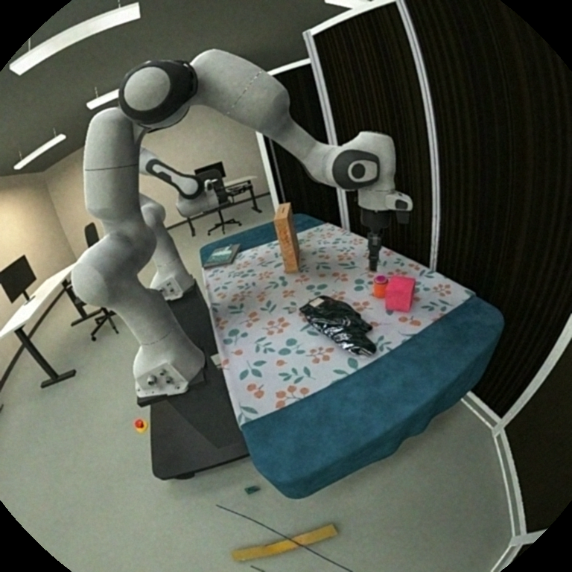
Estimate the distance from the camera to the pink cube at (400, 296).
About 59.7 cm.
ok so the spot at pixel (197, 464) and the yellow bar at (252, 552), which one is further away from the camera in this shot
The spot at pixel (197, 464).
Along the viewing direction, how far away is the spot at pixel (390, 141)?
About 43.2 cm.
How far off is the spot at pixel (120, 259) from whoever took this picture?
About 37.6 cm.
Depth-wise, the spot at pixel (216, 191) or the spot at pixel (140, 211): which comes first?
The spot at pixel (140, 211).
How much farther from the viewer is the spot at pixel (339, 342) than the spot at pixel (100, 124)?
About 31.2 cm.
